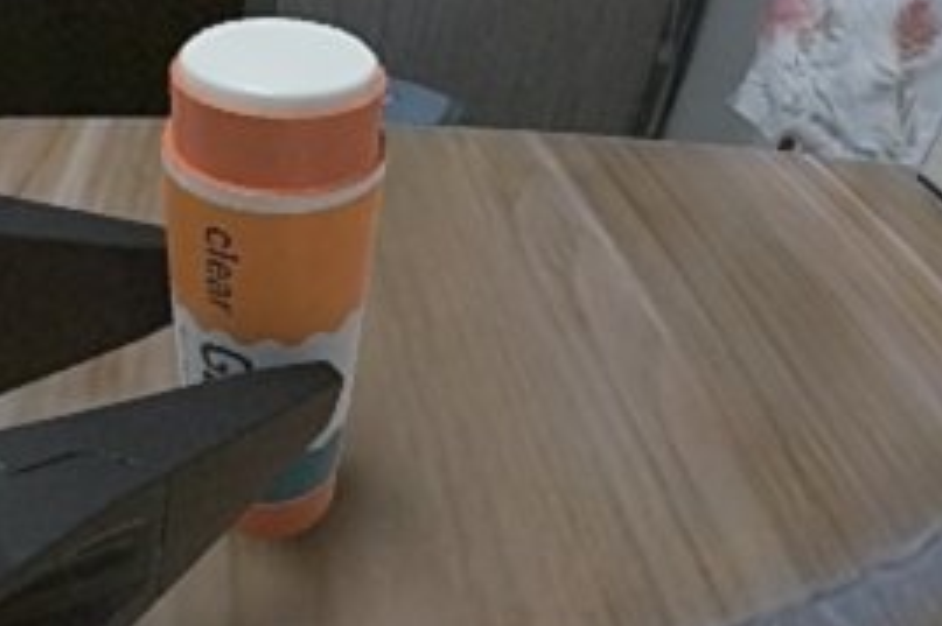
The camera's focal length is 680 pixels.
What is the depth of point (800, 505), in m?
0.136
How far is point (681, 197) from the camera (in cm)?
25.4
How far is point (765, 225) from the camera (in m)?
0.247
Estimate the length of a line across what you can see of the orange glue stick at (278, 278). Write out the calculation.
Physical span ≈ 2.5 cm
Opposite edges: (172, 278), (367, 278)
Span in pixels = 367 - 172 = 195 px
